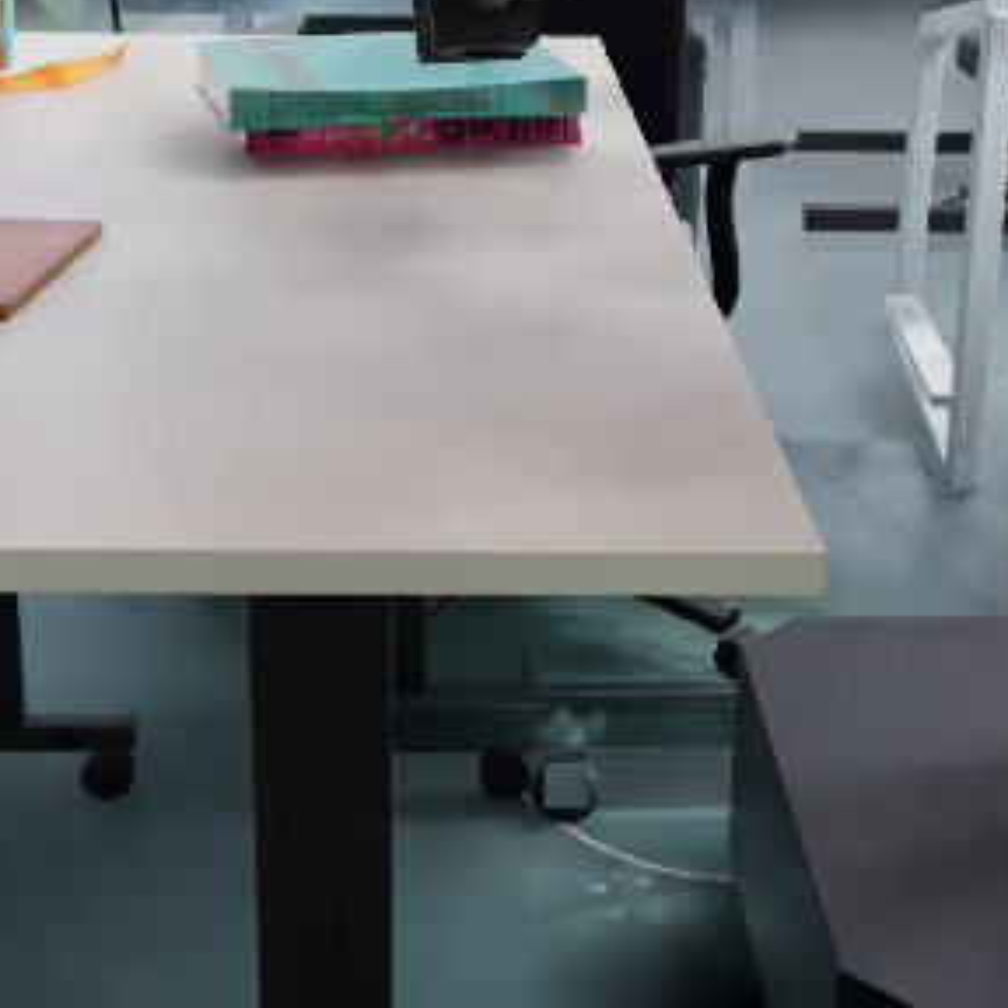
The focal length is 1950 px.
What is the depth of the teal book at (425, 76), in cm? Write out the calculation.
Physical span ≈ 26.0 cm
Edge pixels: (200, 87), (573, 69)
Span in the image = √((573 − 200)² + (87 − 69)²) = 373 px
Depth = focal length × physical span / span in the image = 1950 × 26.0 / 373 = 135.9 cm
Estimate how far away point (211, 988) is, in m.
1.681
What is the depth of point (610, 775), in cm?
202.4
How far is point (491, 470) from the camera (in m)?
0.798
